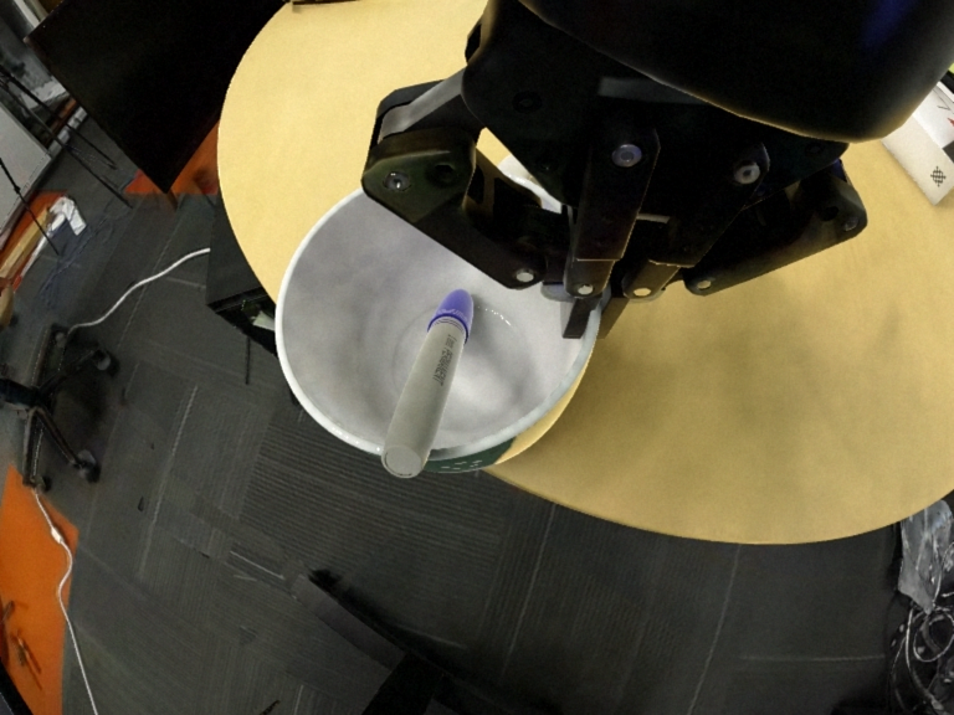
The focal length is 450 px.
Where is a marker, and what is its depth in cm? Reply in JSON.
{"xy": [411, 435], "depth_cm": 11.8}
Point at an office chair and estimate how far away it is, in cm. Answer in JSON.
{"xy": [30, 407], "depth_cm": 91.2}
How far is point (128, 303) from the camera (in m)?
1.179
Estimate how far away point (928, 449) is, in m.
0.193
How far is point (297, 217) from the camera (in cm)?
29.1
